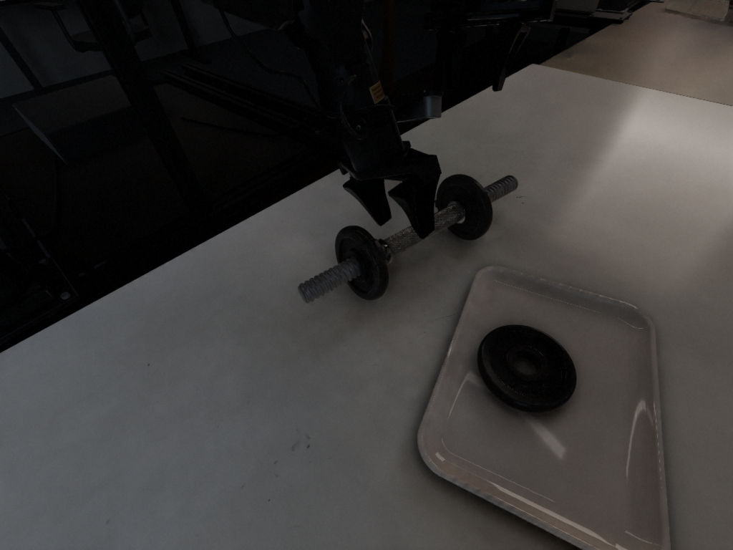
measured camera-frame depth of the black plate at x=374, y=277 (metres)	0.373
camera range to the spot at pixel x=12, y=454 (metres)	0.324
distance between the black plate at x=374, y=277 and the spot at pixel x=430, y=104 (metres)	0.195
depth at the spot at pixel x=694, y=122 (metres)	0.695
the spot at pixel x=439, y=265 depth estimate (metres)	0.462
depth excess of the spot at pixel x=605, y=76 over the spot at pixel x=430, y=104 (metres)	0.517
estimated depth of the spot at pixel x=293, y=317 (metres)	0.415
